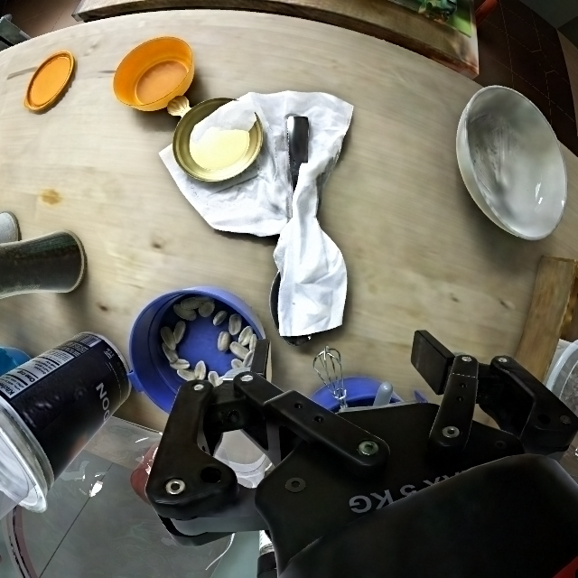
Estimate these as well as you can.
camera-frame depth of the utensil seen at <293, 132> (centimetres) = 20.5
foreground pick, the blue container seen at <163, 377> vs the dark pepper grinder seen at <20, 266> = dark pepper grinder
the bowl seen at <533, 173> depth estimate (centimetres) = 20.7
